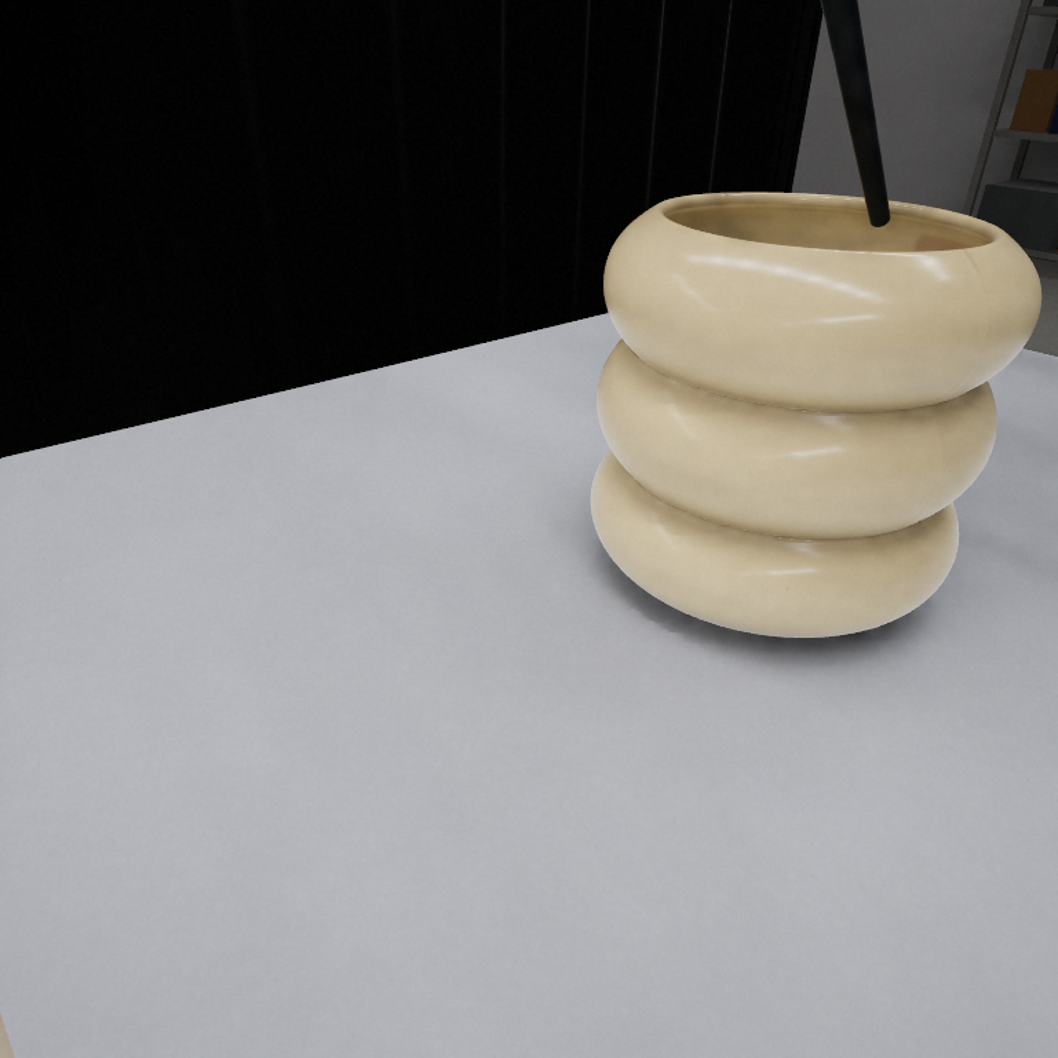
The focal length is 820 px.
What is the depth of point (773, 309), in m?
0.17
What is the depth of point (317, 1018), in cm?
13.2
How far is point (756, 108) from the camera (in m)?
1.37
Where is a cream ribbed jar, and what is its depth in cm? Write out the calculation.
Pixel: (773, 459)
Opposite edges: (596, 403), (997, 427)
Span in the image = sqrt((997 - 596)**2 + (427 - 403)**2) = 402 px
True span ~ 9.6 cm
Depth = focal length * true span / span in the image = 820 * 9.6 / 402 = 19.6 cm
